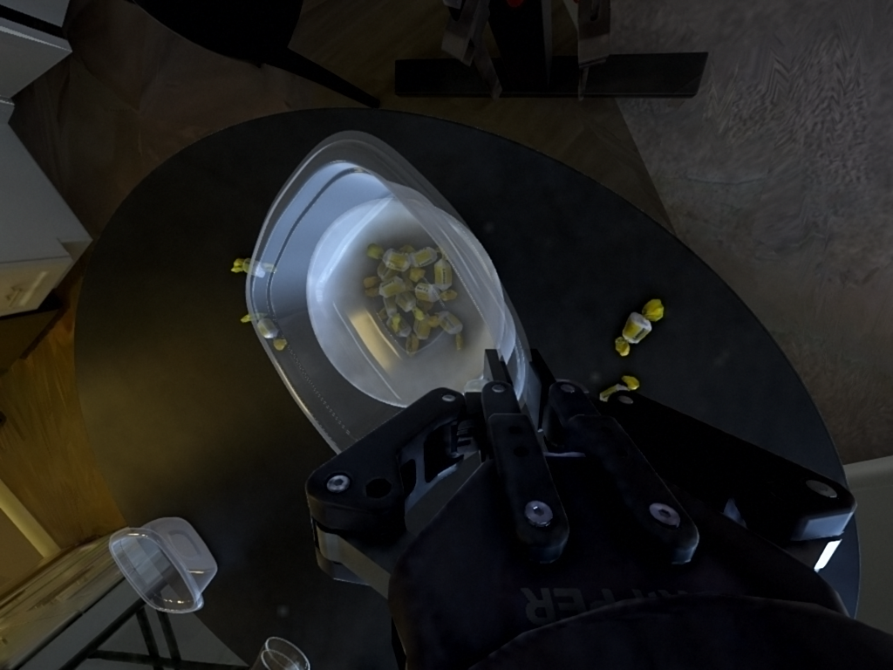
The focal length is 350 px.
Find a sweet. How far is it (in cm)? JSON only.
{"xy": [654, 310], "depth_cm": 27.3}
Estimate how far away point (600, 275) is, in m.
0.285
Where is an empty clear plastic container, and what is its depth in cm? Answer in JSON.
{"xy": [177, 564], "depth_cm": 54.9}
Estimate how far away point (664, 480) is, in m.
0.087
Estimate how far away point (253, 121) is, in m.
0.329
